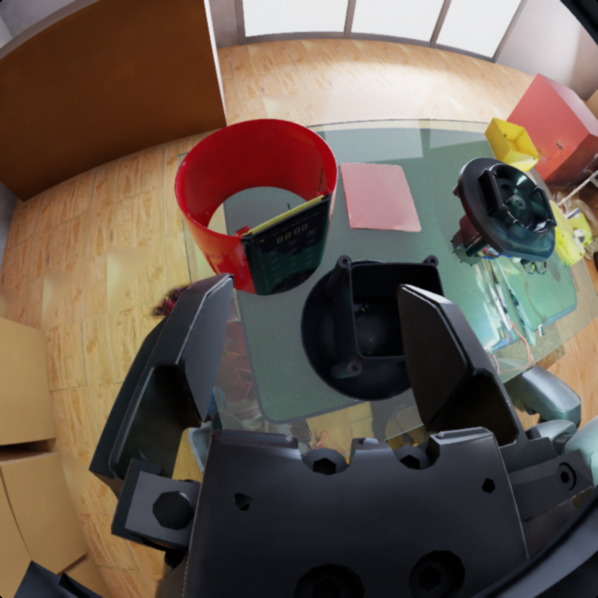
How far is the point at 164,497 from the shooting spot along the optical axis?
1.06 inches

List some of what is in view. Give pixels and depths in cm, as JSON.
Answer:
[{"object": "red housing", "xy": [293, 258], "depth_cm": 35.5}, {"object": "black round motor housing", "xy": [518, 206], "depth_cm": 29.9}, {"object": "yellow box", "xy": [506, 134], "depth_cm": 53.4}]

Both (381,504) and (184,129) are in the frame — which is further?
(184,129)

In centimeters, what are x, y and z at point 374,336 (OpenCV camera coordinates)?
(10.2, 5.1, 38.0)

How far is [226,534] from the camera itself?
19 millimetres

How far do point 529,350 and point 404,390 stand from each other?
0.28 m

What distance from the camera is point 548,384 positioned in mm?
422

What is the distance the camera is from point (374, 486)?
0.078 ft

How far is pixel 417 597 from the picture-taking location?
0.58 inches

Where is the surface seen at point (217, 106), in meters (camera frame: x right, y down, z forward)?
(-0.421, -0.997, 1.234)

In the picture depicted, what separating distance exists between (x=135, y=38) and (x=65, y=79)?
1.270ft

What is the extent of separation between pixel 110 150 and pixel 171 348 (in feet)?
5.89

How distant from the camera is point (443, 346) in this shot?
7.0 centimetres

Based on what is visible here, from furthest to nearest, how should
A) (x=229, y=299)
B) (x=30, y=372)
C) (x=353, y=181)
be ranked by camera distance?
(x=30, y=372) → (x=353, y=181) → (x=229, y=299)

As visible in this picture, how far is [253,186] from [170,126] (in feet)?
4.08

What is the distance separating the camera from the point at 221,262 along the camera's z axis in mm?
332

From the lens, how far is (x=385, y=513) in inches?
0.84

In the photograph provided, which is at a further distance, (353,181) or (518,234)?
(353,181)
